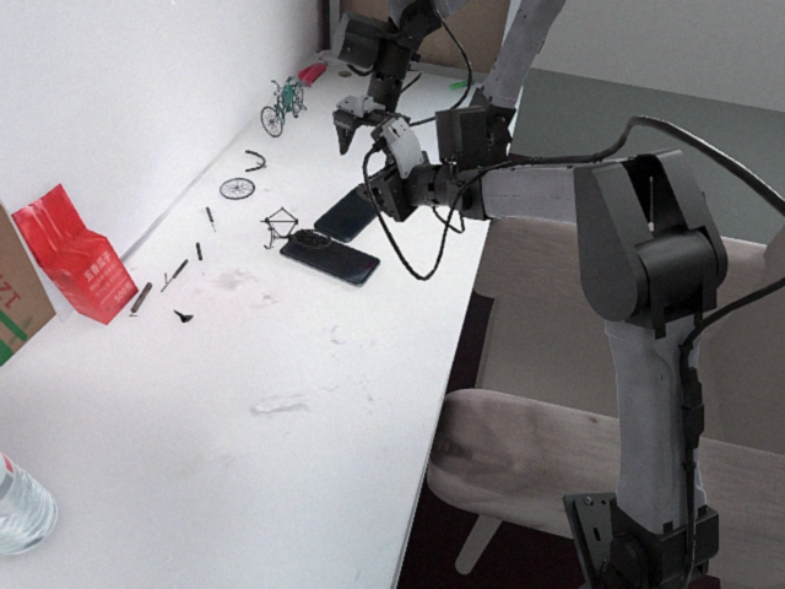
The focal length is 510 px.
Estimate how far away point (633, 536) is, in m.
0.48
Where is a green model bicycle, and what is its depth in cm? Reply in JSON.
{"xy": [285, 95], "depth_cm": 111.9}
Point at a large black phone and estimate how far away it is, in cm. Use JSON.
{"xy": [331, 222], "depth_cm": 94.5}
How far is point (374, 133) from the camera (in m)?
0.71
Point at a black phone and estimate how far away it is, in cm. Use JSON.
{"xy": [333, 261], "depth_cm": 88.2}
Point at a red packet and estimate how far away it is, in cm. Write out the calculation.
Pixel: (109, 284)
Edge pixels: (32, 202), (121, 310)
Apparent size = √((121 − 32)² + (310 − 202)²) = 140 px
Physical size ≈ 20.0 cm
Depth = focal length × physical size ÷ apparent size = 510 × 20.0 ÷ 140 = 72.9 cm
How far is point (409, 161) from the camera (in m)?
0.72
